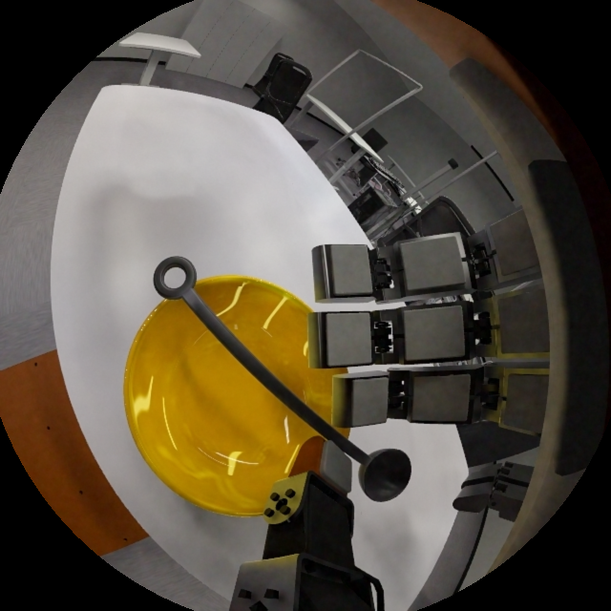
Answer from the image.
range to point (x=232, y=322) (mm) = 160
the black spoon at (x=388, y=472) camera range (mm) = 127
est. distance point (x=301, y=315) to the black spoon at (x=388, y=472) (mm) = 141
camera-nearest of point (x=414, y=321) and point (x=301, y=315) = point (x=414, y=321)
